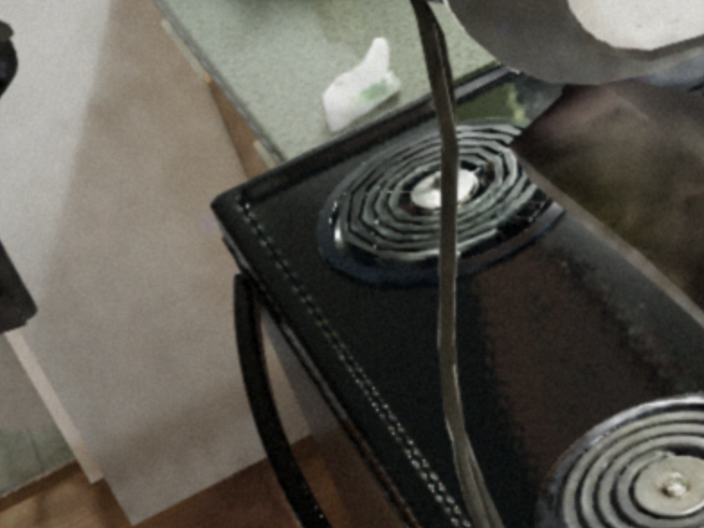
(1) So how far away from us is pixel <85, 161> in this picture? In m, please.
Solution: 2.40 metres
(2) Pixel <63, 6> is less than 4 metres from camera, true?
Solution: yes
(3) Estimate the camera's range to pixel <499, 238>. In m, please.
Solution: 1.36 metres
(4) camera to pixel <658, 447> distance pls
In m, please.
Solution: 1.09 metres
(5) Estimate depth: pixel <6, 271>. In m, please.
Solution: 0.97 metres
